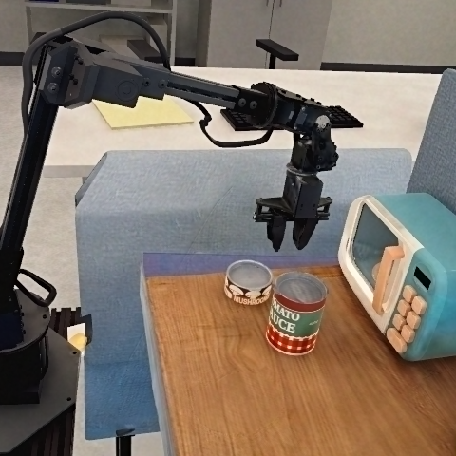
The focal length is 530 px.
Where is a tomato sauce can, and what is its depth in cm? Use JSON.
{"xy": [287, 338], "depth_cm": 65.2}
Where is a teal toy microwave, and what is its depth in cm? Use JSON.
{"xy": [452, 275], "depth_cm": 59.0}
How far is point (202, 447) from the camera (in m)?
0.54
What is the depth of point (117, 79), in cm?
43.4
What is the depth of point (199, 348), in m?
0.66
